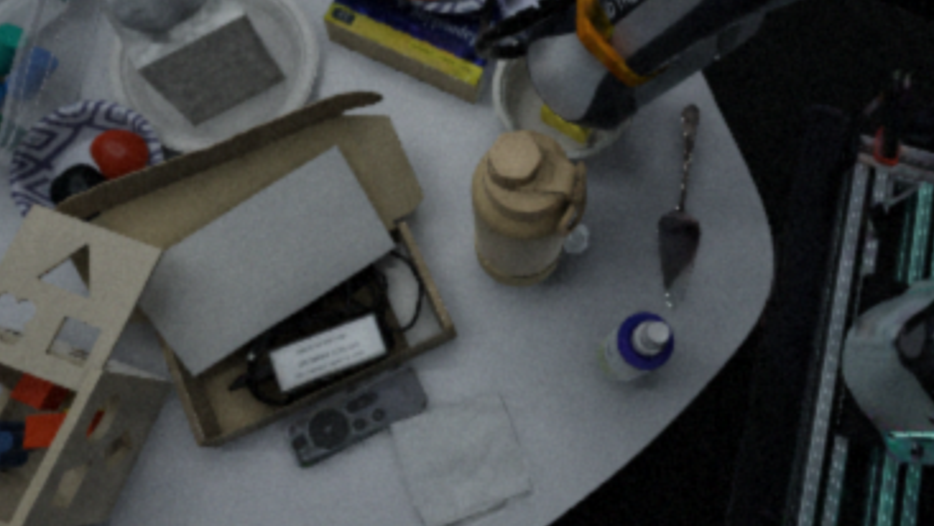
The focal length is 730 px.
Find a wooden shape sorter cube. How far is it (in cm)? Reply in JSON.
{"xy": [100, 468], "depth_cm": 65.6}
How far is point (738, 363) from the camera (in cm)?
155.9
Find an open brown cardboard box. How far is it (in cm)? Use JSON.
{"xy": [389, 180], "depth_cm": 74.5}
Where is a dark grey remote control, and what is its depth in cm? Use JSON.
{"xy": [315, 430], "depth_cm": 72.8}
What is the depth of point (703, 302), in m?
0.79
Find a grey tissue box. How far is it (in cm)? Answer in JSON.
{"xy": [213, 62], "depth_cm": 73.7}
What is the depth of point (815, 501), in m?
0.70
